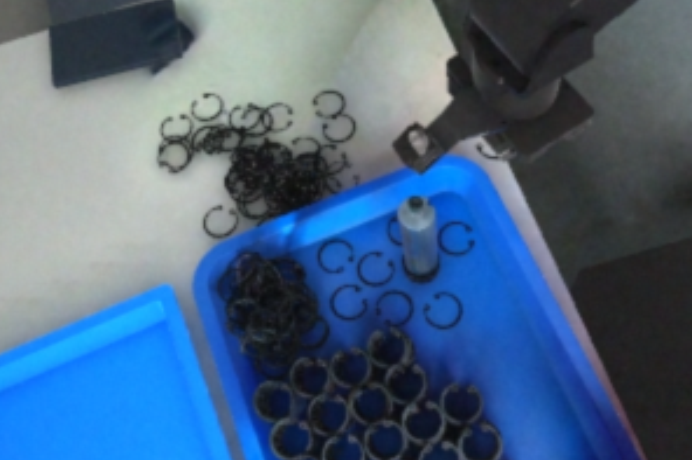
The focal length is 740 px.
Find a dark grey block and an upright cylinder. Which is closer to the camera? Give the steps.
Dark grey block: at (90, 54), depth: about 84.6 cm
Upright cylinder: at (421, 230), depth: about 60.5 cm
Comparison: 60.5 < 84.6
Closer: upright cylinder
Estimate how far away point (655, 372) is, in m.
1.138
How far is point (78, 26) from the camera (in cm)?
86.4
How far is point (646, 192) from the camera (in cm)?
153.5
